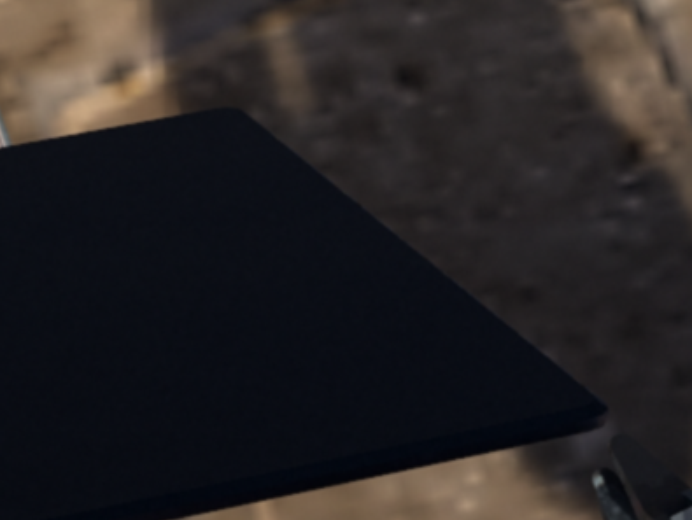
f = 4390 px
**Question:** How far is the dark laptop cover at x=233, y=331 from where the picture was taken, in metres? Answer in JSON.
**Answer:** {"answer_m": 1.29}

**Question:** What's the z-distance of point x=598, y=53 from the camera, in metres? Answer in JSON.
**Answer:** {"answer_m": 1.68}

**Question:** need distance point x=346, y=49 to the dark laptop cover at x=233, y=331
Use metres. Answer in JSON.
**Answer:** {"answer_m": 0.40}

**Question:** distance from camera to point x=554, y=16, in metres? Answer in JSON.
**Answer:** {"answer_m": 1.68}

